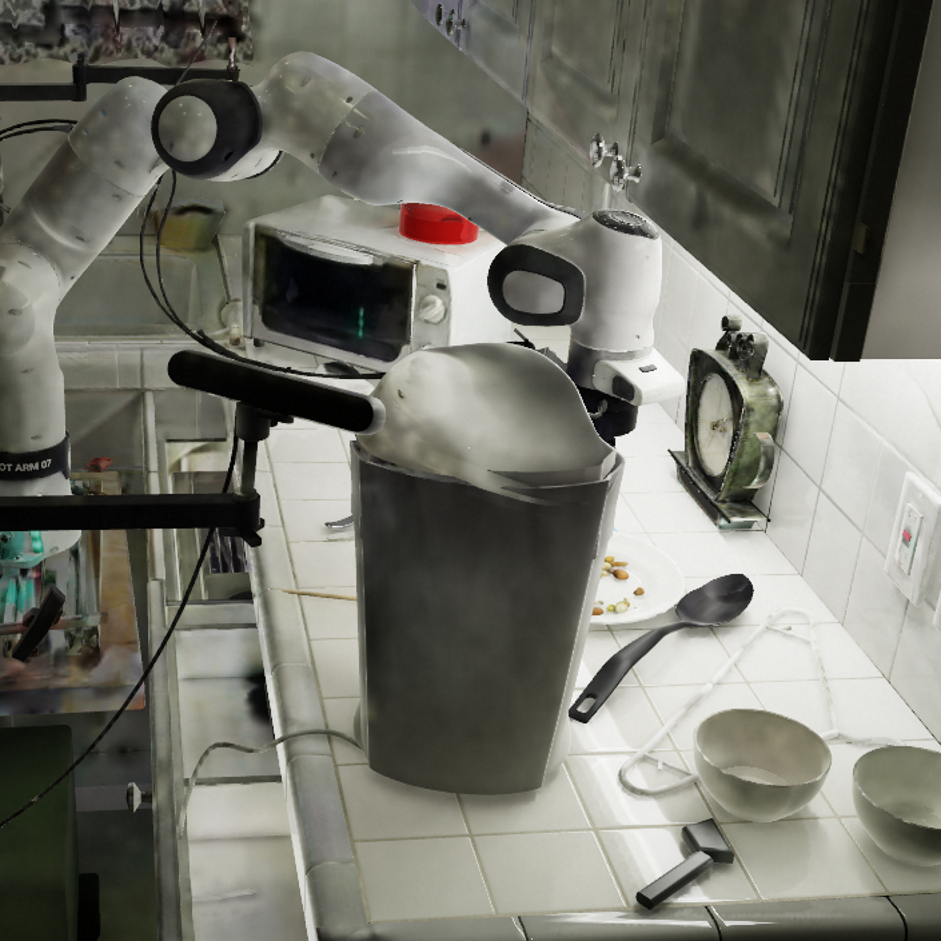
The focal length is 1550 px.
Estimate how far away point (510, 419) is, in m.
1.286
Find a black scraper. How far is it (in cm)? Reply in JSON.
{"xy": [708, 846], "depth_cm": 131.0}
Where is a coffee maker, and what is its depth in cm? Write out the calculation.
Location: (509, 457)
Edges: (487, 343), (487, 795)
Size in the image = 795 - 343 = 452 px
Physical size ≈ 39.8 cm
Distance = focal length * physical size / size in the image = 1550 * 39.8 / 452 = 136.5 cm
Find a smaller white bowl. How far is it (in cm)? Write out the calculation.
Location: (728, 752)
Edges: (695, 765), (831, 765)
Size in the image = 831 - 695 = 136 px
Physical size ≈ 11.9 cm
Distance = focal length * physical size / size in the image = 1550 * 11.9 / 136 = 135.6 cm
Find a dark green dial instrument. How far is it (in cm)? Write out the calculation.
Location: (718, 399)
Edges: (714, 525), (737, 315)
Size in the image = sqrt((737 - 714)^2 + (525 - 315)^2) = 211 px
Physical size ≈ 25.8 cm
Distance = focal length * physical size / size in the image = 1550 * 25.8 / 211 = 189.5 cm
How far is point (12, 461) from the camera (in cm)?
189.5
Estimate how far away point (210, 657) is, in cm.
186.0
